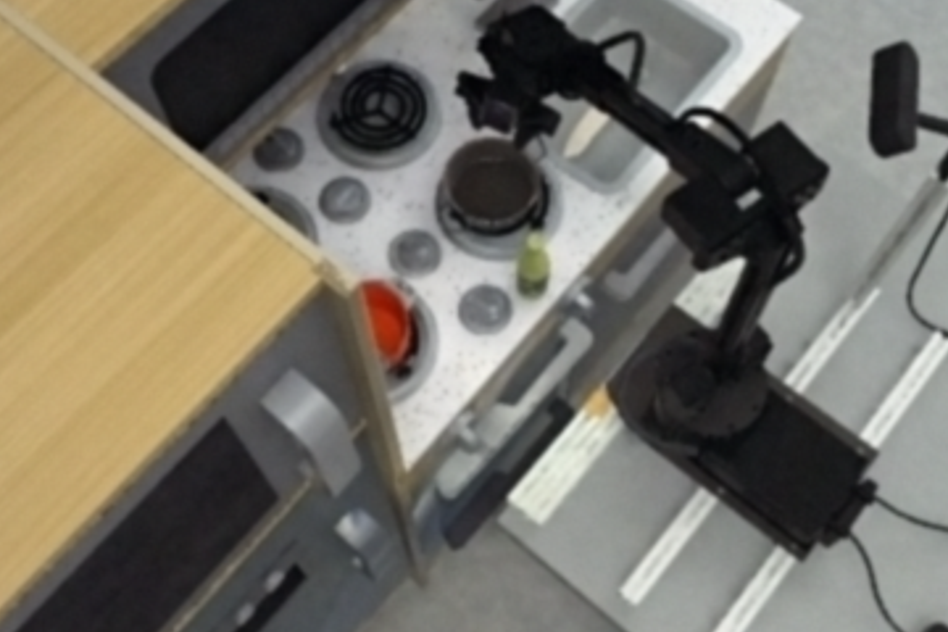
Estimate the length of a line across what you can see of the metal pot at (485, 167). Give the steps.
True size: about 9.8 cm
Edge pixels: (444, 186), (539, 182)
Size in pixels = sqrt((539 - 444)^2 + (186 - 182)^2) = 95 px
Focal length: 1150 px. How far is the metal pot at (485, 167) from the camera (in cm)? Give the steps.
Depth = focal length * true size / size in pixels = 1150 * 9.8 / 95 = 118.6 cm
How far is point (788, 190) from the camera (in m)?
0.752
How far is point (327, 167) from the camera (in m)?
1.219
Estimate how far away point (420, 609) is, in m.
1.618
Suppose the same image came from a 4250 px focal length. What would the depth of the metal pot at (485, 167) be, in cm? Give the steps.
Depth = focal length * true size / size in pixels = 4250 * 9.8 / 95 = 438.4 cm
